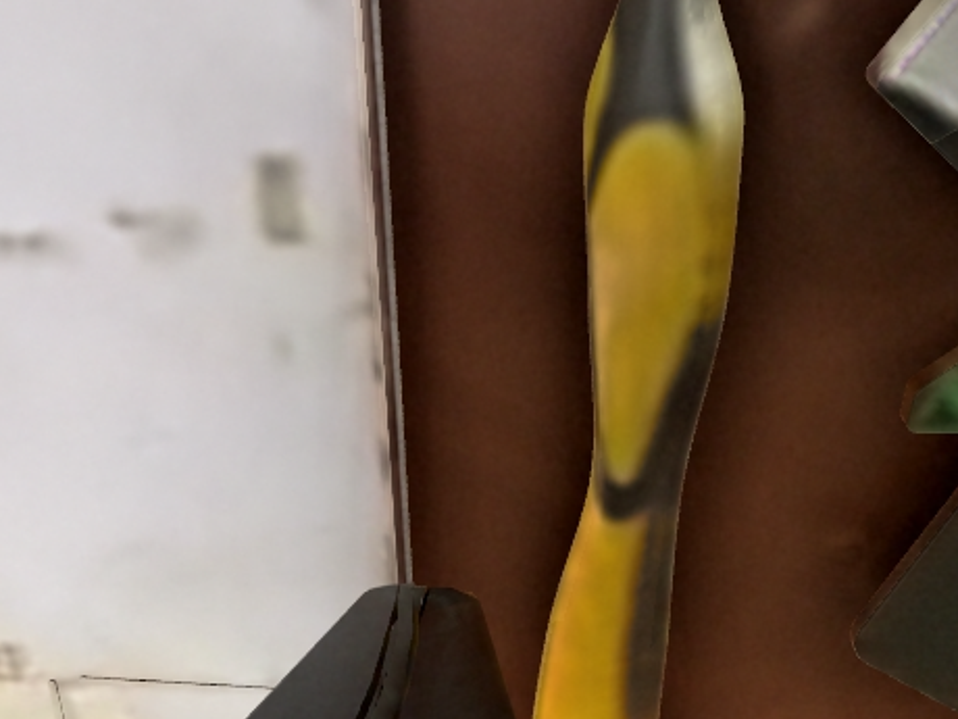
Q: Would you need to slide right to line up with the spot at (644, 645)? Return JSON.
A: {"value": true}
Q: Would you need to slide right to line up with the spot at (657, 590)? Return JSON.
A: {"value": true}
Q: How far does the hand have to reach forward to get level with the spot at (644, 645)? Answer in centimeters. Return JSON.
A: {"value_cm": 3.0}
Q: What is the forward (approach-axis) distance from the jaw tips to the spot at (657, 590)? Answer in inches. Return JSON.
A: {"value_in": 1.2}
